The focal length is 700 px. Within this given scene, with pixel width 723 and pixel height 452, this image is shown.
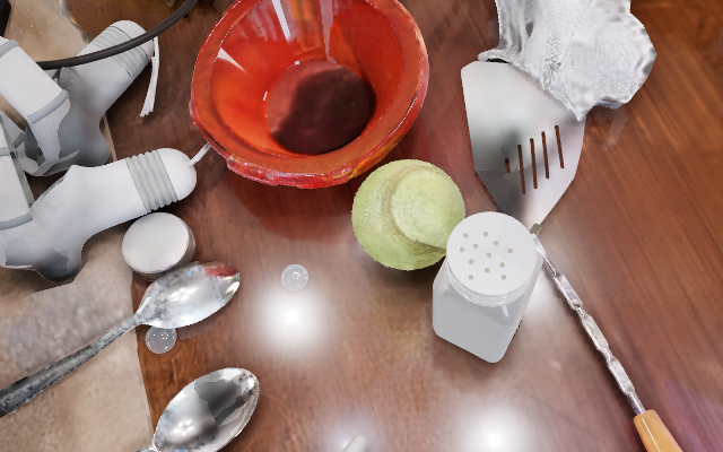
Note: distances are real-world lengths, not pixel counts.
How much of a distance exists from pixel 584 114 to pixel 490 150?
0.06 metres

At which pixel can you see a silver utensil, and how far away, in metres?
(164, 300), 0.410 metres

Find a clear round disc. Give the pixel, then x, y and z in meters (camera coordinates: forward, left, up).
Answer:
[154,336], at (0.414, 0.122, -0.065)

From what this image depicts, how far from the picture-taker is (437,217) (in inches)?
14.81

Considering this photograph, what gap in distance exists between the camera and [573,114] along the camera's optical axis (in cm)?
45.7

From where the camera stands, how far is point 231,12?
0.46m

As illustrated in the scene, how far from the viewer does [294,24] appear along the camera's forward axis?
47.1cm

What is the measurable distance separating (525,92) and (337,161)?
0.483 ft

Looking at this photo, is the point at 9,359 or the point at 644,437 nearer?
the point at 644,437

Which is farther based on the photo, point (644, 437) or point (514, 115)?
point (514, 115)

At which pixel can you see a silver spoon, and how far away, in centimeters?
(193,410), 40.0 centimeters

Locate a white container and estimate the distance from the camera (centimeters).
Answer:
(489,318), 32.4 centimeters

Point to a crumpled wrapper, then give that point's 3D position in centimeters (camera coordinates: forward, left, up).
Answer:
[573, 66], at (44.2, -13.3, 10.0)

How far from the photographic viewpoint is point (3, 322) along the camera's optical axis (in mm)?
407

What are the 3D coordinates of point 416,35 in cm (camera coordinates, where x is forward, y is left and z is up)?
(42.8, -3.3, 11.6)

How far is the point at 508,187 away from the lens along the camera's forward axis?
43.9 centimetres

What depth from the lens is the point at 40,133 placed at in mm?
413

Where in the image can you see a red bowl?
[342, 101]

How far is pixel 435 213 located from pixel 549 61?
0.486ft

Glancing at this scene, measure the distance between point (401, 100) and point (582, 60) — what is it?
0.12 m

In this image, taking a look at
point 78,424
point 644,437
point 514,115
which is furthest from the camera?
point 514,115

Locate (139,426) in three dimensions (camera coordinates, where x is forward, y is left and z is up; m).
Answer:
(0.394, 0.125, -0.112)

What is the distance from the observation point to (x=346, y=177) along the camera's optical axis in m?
0.40
